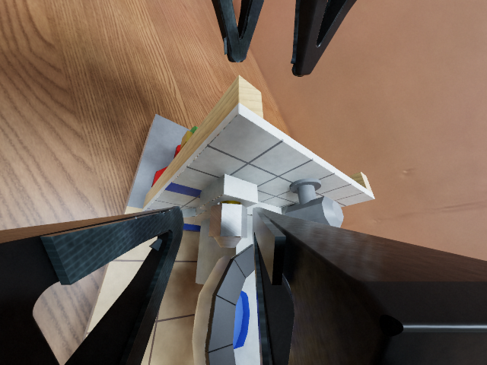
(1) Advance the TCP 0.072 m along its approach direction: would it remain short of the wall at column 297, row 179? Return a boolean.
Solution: False
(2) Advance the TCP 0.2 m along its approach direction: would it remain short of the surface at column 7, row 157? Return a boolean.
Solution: False
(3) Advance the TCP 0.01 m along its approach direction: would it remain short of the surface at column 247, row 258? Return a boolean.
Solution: True
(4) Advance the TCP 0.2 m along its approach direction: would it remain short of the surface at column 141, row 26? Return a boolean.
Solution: True
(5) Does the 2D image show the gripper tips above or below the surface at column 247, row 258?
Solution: Above
